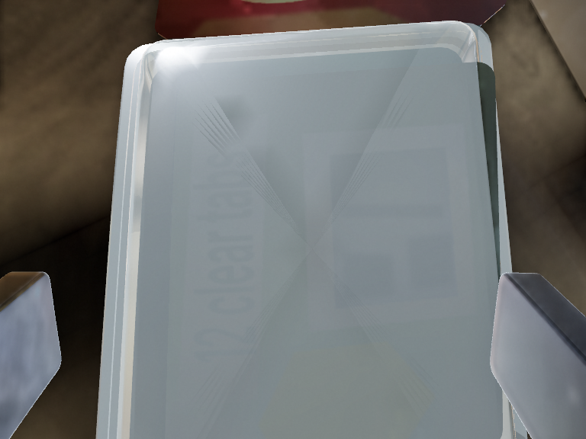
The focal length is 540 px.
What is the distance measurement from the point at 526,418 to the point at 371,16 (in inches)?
4.45

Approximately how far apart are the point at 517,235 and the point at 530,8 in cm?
7.5

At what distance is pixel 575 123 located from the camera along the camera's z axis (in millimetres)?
162

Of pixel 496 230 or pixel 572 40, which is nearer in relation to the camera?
pixel 496 230

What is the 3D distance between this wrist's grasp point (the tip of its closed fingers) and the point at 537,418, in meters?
0.06

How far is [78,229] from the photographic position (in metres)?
0.14

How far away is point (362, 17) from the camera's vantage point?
0.15 meters

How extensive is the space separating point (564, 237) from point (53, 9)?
0.17m

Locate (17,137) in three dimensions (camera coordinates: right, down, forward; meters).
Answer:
(-0.078, -0.023, 0.151)

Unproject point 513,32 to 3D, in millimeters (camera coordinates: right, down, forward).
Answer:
(69, -59, 170)

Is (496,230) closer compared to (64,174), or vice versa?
(496,230)

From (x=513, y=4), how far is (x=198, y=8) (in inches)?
3.86

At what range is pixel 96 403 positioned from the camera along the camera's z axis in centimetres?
13.5

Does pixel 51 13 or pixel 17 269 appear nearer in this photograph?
pixel 17 269

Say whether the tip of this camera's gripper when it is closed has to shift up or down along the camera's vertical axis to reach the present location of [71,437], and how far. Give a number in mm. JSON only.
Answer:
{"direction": "down", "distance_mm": 39}

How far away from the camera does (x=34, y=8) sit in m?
0.17

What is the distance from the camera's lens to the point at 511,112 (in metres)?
0.17

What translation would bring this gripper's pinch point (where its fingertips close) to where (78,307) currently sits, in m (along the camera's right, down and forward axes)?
(-0.053, 0.007, 0.024)

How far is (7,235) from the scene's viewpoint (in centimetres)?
14.5

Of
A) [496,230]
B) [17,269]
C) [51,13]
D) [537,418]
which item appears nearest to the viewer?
[537,418]

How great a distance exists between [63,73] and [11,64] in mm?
18

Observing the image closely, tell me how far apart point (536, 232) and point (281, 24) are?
0.09 meters

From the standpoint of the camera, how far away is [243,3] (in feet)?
0.51

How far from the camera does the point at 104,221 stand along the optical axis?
0.14 meters

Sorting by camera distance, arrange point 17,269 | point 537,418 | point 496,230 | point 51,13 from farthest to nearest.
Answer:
point 51,13
point 17,269
point 496,230
point 537,418

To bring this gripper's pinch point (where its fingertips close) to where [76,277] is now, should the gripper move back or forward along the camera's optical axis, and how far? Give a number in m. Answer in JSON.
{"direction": "forward", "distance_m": 0.025}

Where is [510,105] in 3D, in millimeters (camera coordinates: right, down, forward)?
(67, -35, 166)
